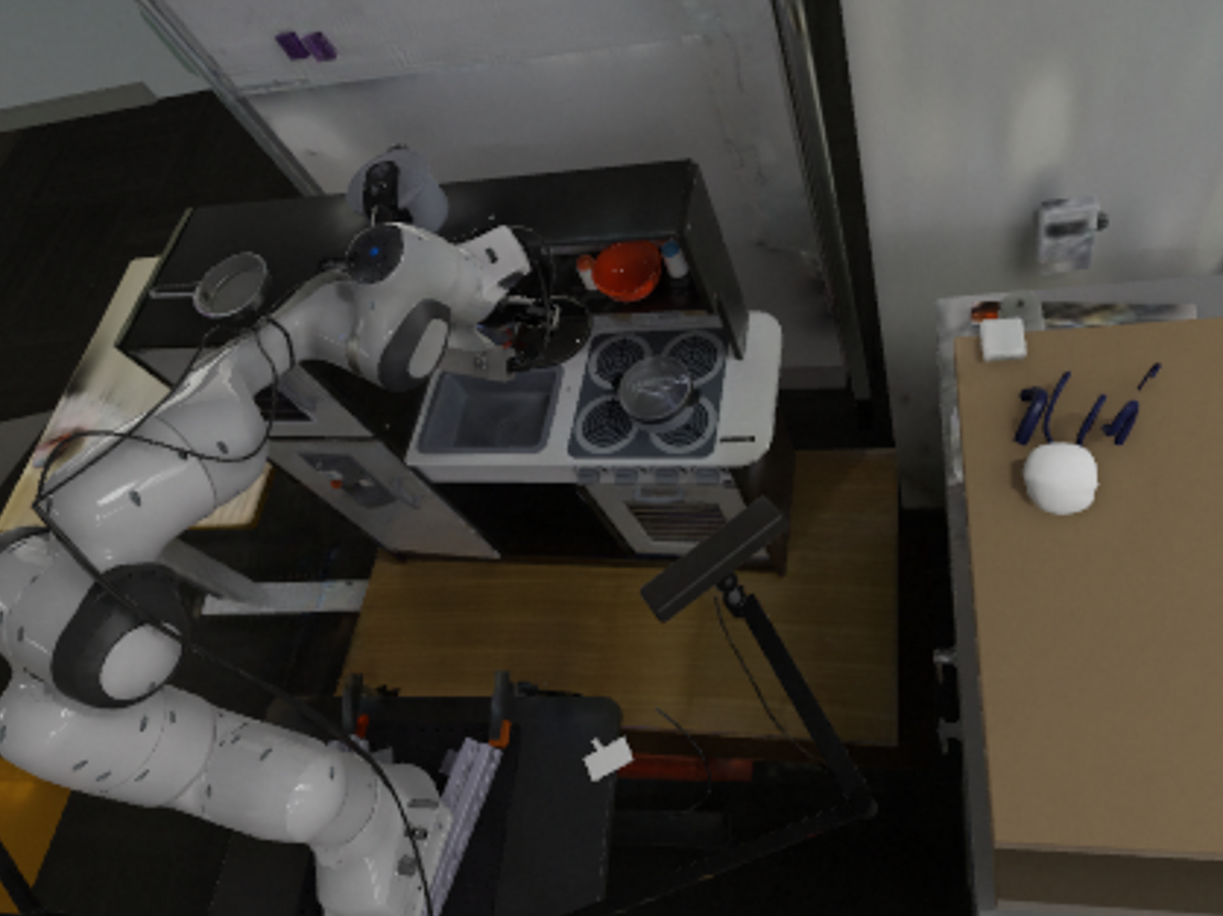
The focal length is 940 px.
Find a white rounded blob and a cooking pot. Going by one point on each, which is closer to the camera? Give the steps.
White rounded blob: at (1072, 478), depth ≈ 82.2 cm
Cooking pot: at (662, 411), depth ≈ 158.6 cm
Compare the depths: 82.2 < 158.6
Answer: white rounded blob
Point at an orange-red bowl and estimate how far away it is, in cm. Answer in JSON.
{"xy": [612, 267], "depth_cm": 147.2}
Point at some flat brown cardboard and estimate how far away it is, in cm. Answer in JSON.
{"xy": [1148, 651], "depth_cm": 76.3}
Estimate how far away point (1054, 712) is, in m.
0.757
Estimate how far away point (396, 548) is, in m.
2.099
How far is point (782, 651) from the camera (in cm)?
105.7
